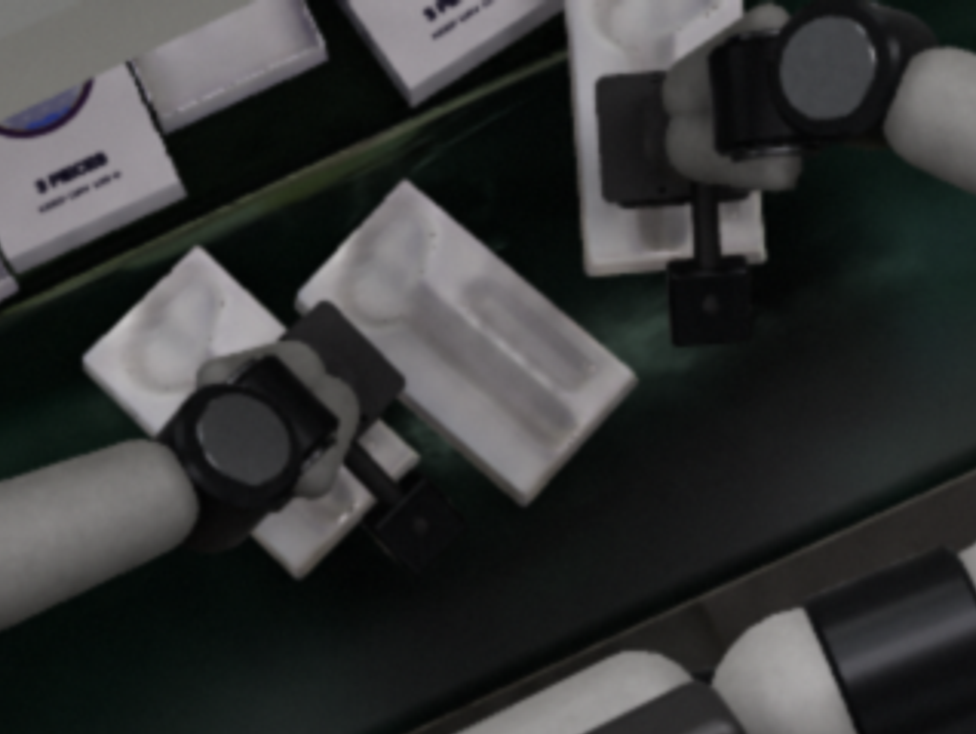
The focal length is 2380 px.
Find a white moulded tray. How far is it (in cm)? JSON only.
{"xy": [547, 397], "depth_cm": 136.5}
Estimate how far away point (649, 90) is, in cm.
122.4
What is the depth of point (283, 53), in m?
1.41
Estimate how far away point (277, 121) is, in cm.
140.3
